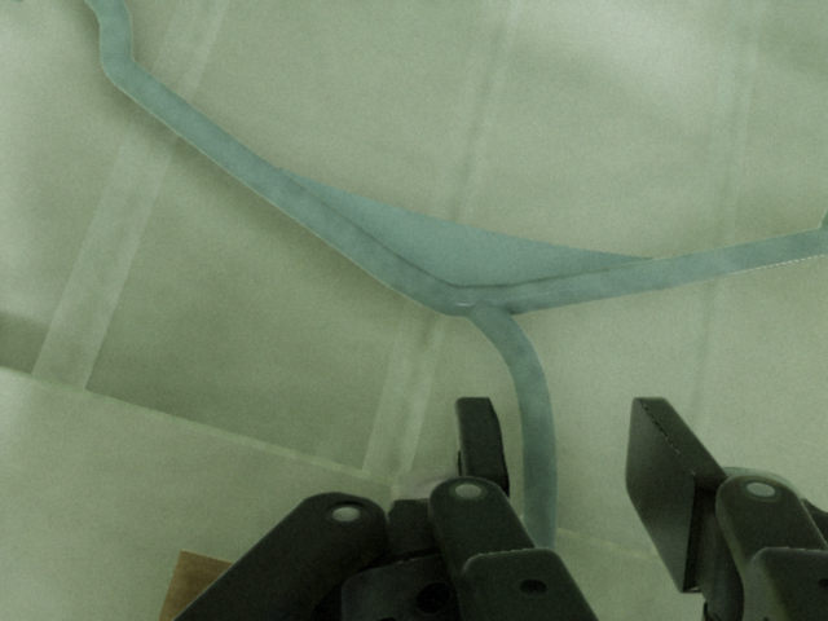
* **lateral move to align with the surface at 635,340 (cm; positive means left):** -3.7
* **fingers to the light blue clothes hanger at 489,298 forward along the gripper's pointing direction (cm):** 1.6
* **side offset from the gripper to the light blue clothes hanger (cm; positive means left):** 1.3
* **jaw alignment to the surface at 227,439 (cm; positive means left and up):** 7.2, -0.5
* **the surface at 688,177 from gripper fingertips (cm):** 12.7
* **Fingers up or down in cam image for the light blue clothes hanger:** up
